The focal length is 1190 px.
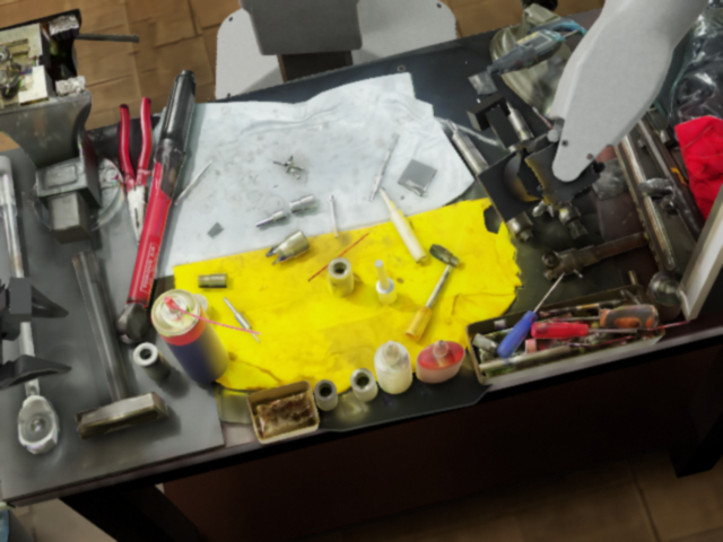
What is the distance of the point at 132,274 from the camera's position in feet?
5.00

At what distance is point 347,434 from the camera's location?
1.58 m

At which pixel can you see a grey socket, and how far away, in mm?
(324, 398), 1396 mm

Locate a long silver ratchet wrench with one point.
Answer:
[36, 428]

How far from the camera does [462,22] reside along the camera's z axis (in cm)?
280.7

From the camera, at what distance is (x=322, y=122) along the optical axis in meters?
1.62

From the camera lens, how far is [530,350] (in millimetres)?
1435

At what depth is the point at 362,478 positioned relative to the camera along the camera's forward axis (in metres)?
2.12

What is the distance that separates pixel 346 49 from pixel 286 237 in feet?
1.55

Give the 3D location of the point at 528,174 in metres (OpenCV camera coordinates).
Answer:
(0.187, -0.108, 1.332)

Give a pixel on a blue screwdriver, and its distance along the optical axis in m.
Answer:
[507,347], 1.432 m

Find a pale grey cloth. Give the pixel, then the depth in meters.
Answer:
[346,121], 1.617 meters

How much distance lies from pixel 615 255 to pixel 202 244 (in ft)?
1.76

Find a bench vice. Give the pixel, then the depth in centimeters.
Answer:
[55,154], 154.0 centimeters

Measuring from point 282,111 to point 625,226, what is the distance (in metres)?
0.49

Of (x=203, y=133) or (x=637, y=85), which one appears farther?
(x=203, y=133)

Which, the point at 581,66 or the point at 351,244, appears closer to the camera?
the point at 581,66

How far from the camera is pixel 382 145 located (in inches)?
62.93

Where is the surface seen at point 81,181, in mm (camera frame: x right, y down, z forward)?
(-362, -116, 1538)

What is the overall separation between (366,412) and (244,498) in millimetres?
739

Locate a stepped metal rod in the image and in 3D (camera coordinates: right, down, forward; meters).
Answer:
(471, 158), at (0.145, -0.148, 1.567)

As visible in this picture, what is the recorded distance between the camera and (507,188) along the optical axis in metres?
1.39
